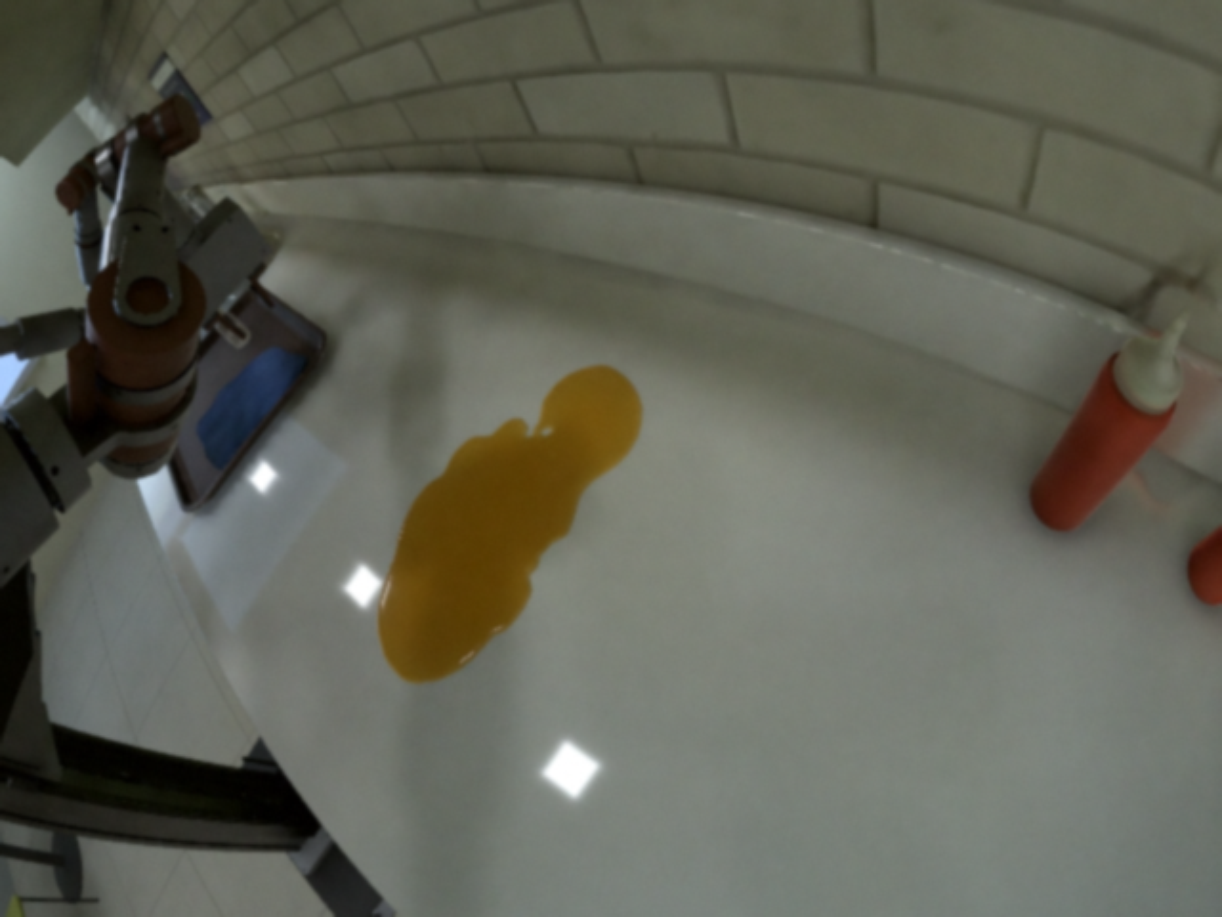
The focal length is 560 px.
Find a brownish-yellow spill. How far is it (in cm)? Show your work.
Location: (489, 585)
Opposite edges: (464, 636), (504, 550)
Size in the image = √((504 − 464)² + (636 − 550)²) = 95 px
Physical size ≈ 7.4 cm
Depth = focal length × physical size / size in the image = 560 × 7.4 / 95 = 43.6 cm
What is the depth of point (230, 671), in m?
0.452
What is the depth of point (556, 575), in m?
0.408
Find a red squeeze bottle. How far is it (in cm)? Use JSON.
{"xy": [1108, 434], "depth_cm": 21.6}
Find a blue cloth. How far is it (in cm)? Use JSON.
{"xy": [266, 373], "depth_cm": 67.6}
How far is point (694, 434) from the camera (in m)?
0.434
